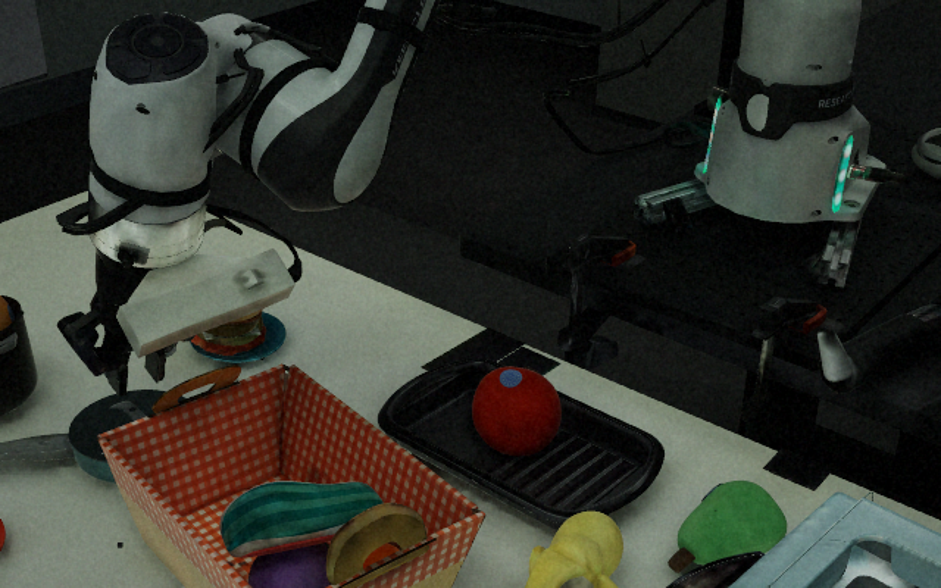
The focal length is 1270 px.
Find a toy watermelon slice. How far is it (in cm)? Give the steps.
Pixel: (277, 504)
Edge pixels: (219, 528), (379, 496)
Size in pixels = sqrt((379 - 219)^2 + (528 - 496)^2) = 163 px
True size: about 11.7 cm
Depth = focal length * true size / size in pixels = 1270 * 11.7 / 163 = 91.2 cm
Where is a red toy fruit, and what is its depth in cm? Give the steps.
Pixel: (527, 419)
Edge pixels: (472, 410), (561, 410)
Size in pixels = 561 - 472 = 89 px
True size: about 7.9 cm
Depth = focal length * true size / size in pixels = 1270 * 7.9 / 89 = 112.7 cm
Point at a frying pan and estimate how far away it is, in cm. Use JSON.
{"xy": [31, 452], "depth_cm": 110.1}
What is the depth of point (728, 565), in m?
0.740
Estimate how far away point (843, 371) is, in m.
1.099
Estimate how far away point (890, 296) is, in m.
1.269
